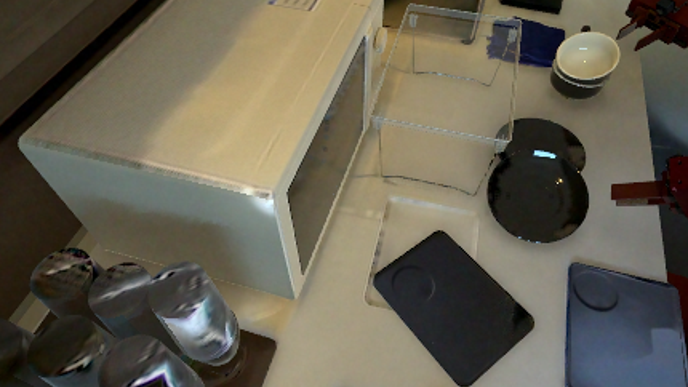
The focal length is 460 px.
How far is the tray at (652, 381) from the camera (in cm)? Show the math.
Real size ≈ 15.7 cm
Opposite edges: (566, 342), (684, 345)
Apparent size = √((684 - 566)² + (345 - 342)²) = 118 px
Depth = focal length · real size / apparent size = 460 · 15.7 / 118 = 61.2 cm
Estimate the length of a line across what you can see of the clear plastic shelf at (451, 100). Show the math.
Real size ≈ 21.4 cm
Opposite edges: (376, 90), (513, 110)
Apparent size = √((513 - 376)² + (110 - 90)²) = 138 px
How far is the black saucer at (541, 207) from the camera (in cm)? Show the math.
Real size ≈ 15.4 cm
Opposite edges: (486, 195), (588, 195)
Apparent size = 588 - 486 = 102 px
Depth = focal length · real size / apparent size = 460 · 15.4 / 102 = 69.5 cm
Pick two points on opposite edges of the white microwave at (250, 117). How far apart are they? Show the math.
Real size ≈ 38.2 cm
Opposite edges: (86, 73), (358, 146)
Apparent size = √((358 - 86)² + (146 - 73)²) = 282 px
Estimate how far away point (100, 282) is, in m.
0.45
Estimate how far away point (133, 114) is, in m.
0.53
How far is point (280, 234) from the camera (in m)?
0.50
